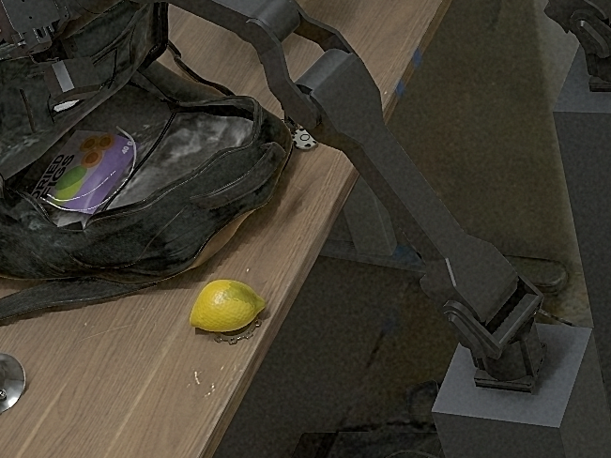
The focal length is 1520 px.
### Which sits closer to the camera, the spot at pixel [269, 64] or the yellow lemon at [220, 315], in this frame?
The spot at pixel [269, 64]

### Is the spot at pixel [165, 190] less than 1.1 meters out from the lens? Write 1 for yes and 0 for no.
0

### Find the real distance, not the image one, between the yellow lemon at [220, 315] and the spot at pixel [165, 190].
~0.18 meters

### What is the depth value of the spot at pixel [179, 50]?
~2.26 meters

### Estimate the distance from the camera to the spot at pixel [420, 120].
~2.83 meters

